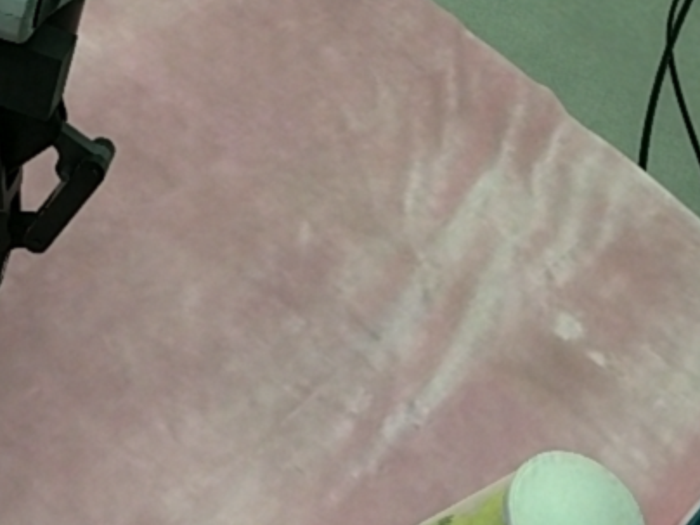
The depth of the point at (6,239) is 51.2 centimetres.
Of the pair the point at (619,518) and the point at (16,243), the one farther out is the point at (619,518).
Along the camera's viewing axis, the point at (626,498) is 61.0 centimetres out.
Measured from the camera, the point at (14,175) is 51.5 centimetres away.
